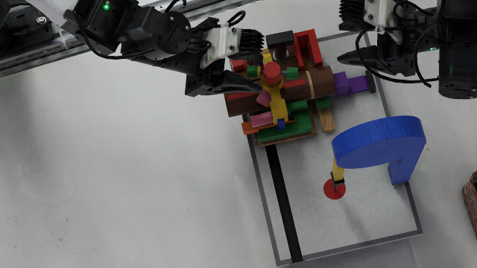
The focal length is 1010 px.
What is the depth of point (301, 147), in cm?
155.2
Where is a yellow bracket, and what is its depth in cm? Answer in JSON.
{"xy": [276, 100], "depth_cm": 146.8}
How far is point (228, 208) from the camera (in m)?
1.607
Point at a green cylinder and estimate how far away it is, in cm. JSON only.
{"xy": [288, 74], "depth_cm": 144.6}
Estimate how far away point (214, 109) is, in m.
1.658
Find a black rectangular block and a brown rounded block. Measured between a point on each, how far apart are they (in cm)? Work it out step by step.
Black rectangular block: pixel (288, 39), depth ≈ 151.1 cm
Brown rounded block: pixel (322, 80), depth ≈ 152.1 cm
Gap in the image plane ≈ 8.0 cm
Depth gap = 152.1 − 151.1 = 1.0 cm
Total distance = √(gap in the image plane² + depth gap²) = √(8.0² + 1.0²) = 8.1 cm
